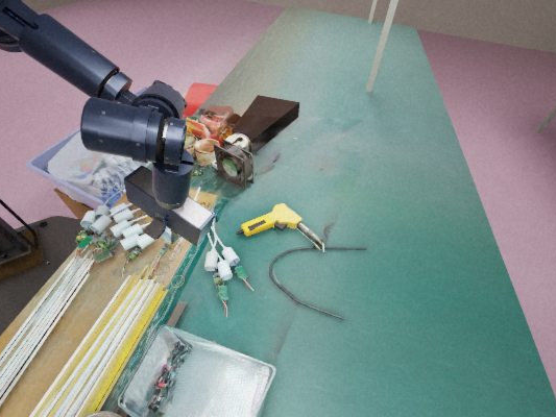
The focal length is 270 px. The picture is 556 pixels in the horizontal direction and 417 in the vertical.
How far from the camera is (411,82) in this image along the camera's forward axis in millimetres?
1444

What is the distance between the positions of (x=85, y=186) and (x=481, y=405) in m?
1.487

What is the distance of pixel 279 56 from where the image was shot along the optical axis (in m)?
1.590

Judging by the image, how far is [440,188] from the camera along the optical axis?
2.929ft

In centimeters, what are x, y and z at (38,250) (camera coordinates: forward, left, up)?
(110.0, 92.1, -16.3)

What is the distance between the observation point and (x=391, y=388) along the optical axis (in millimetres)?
512

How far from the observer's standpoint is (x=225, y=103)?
120.2 centimetres

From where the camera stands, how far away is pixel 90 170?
1.239 metres

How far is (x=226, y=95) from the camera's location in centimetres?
125.2

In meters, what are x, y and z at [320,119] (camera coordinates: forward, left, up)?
(1.152, -0.186, 0.382)

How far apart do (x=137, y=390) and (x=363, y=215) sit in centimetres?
66.2

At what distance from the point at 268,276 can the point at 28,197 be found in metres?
1.967

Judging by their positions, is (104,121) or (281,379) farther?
(281,379)

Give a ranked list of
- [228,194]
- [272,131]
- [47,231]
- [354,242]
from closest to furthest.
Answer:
[354,242]
[228,194]
[272,131]
[47,231]

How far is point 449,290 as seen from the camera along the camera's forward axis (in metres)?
0.648

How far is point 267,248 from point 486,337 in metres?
0.541

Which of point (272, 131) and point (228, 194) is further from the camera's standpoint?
point (272, 131)
